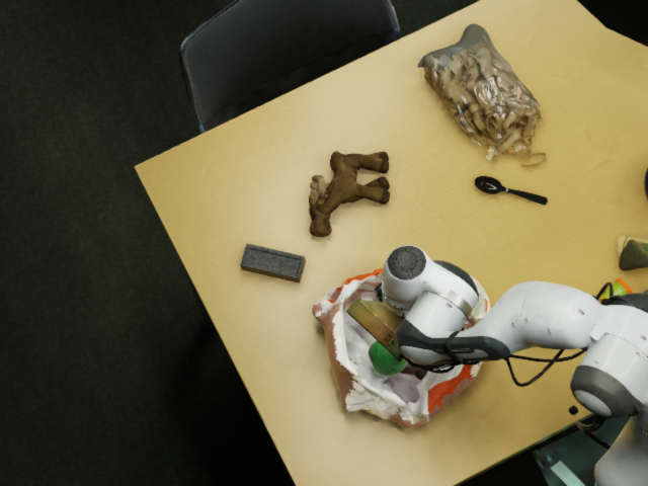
**4.4 m: is the brown toy @ 378,161 farther than that from the camera? Write 1 for yes and 0 for no.**
0

**please estimate depth for the black spoon @ 488,184
Report lengths in m.**
Looks like 3.15 m.

**So how far away from us is the dark grey block @ 290,268 in this picture in m?**
Estimated at 3.07 m.

**Estimate the distance between the camera and the point at 189,191. Report lengths in m.**
The camera is 3.17 m from the point at 189,191.

**The point at 536,172 nearer to the lens than the point at 638,335? Write 1 for yes and 0 for no.**
0

**Give me the depth of the point at 252,128. Report lengths in m.**
Roughly 3.21 m.

**distance from camera to the point at 433,117 in m?**
Approximately 3.21 m.

**From this vantage point, how far off is the point at 398,411 in m?**
About 2.94 m from the camera.

